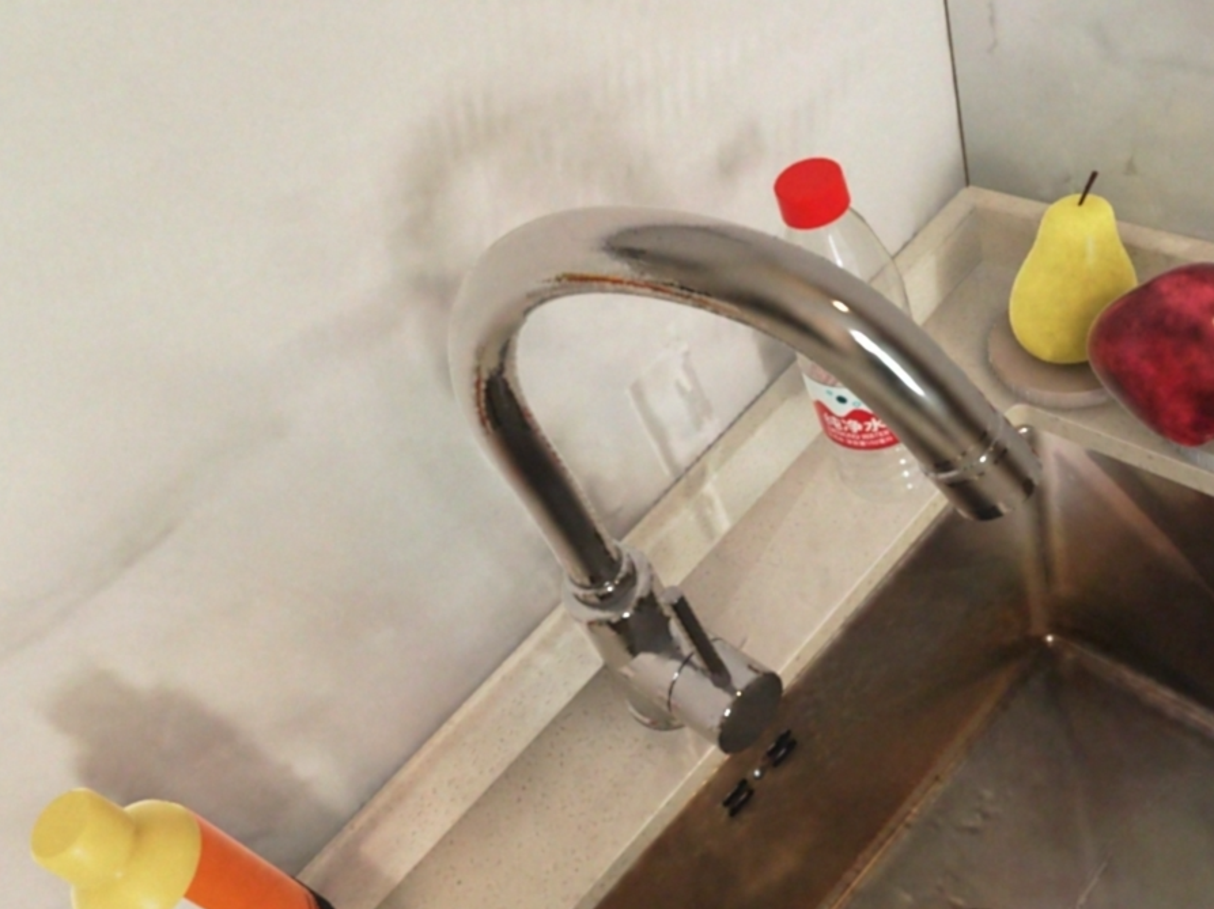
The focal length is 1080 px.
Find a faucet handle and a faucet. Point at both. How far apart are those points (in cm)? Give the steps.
Faucet handle: pixel (736, 688), depth ≈ 47.5 cm
Faucet: pixel (684, 273), depth ≈ 29.1 cm
Difference across the image ≈ 15.2 cm
Depth difference = 47.5 - 29.1 = 18.4 cm
Straight-line distance = sqrt(difference across the image^2 + depth difference^2) = sqrt(15.2^2 + 18.4^2) = 23.9 cm
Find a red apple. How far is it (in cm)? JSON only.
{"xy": [1211, 328], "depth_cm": 49.1}
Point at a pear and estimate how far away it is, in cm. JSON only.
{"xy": [1073, 275], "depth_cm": 56.5}
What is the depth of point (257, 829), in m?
0.513
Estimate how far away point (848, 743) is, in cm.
62.6
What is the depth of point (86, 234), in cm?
35.5
